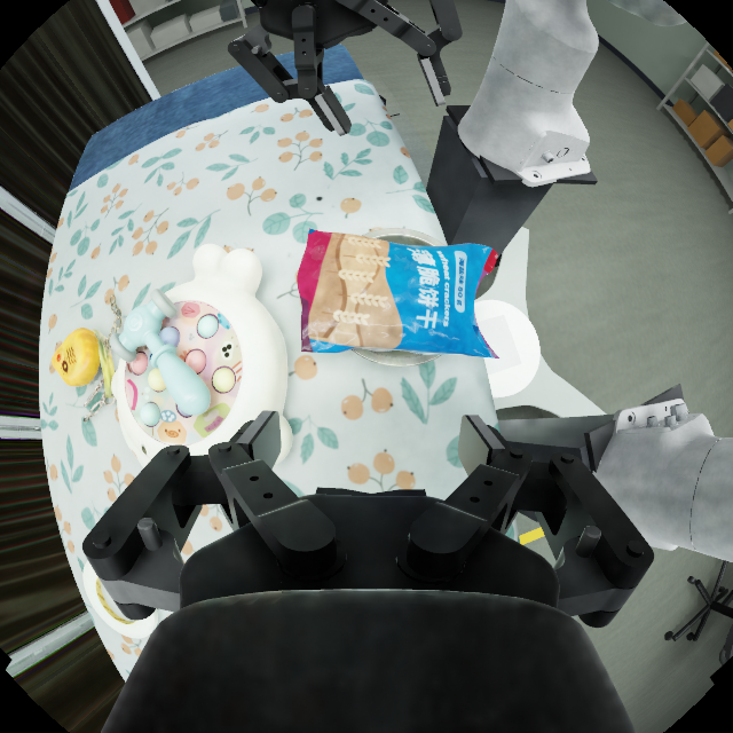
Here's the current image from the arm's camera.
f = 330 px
- the light blue toy hammer at 150,314 depth (from camera): 25.0 cm
- camera depth of the point at 12,391: 49.1 cm
- the orange yellow toy at 73,362 z-depth: 28.6 cm
- viewer distance to the point at 202,388: 24.5 cm
- closer to viewer the snack bag at 411,315 vs the point at 278,8: the point at 278,8
- distant one of the point at 73,239, the point at 110,599: the point at 73,239
